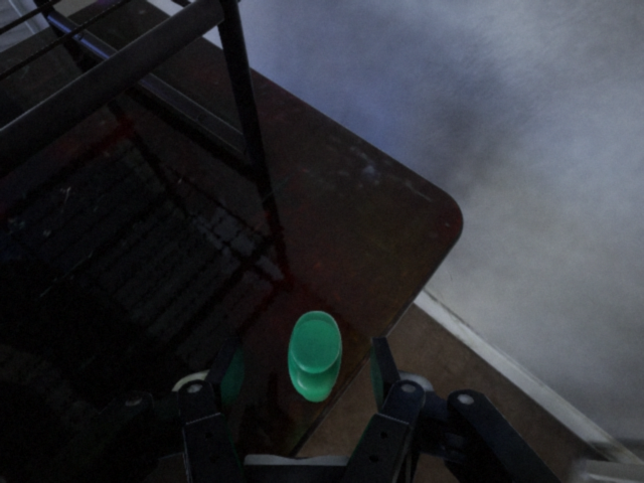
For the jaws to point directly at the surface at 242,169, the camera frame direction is up.
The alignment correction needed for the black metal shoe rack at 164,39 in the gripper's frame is 6.9 cm to the left and 14.9 cm up.
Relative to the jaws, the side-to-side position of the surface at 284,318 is 2.0 cm to the left.
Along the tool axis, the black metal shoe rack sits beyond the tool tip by 2.8 cm.
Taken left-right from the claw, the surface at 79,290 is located 17.3 cm to the left.
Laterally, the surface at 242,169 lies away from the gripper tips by 6.4 cm to the left.
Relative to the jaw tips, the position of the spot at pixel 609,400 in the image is lower.
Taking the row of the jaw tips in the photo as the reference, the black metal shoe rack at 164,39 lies above it.
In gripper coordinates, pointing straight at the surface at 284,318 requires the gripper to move down.
